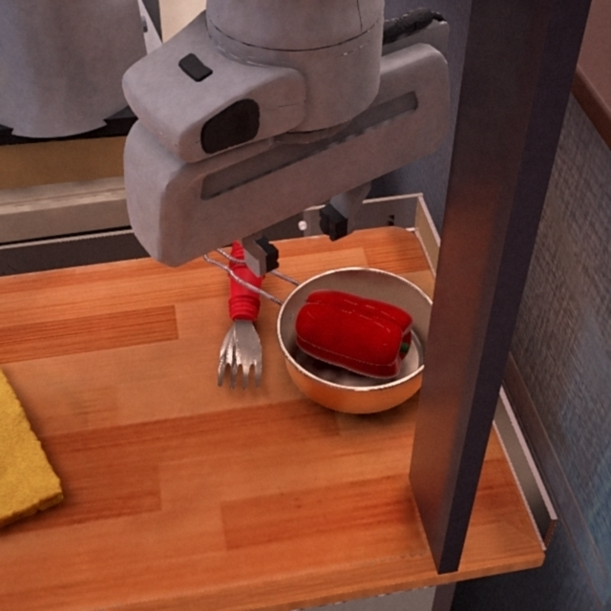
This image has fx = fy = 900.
Q1. How far off is the red handled fork located at <240, 305> from whoever took this picture? Give it in metres. Answer in a sentence.
A1. From the lens, the red handled fork located at <240, 305> is about 0.585 m away.

Q2. Which is nearer in depth, the spot at <21, 160> or the red bell pepper located at <338, 341>? Answer in a sentence.
A2. Of the spot at <21, 160> and the red bell pepper located at <338, 341>, the one in front from the camera's view is the red bell pepper located at <338, 341>.

Q3. What's the as-the-crow-flies distance from the spot at <514, 80> to the red handled fork located at <240, 305>? Give it in metres. Answer in a sentence.
A3. The distance separating the spot at <514, 80> and the red handled fork located at <240, 305> is roughly 0.336 m.

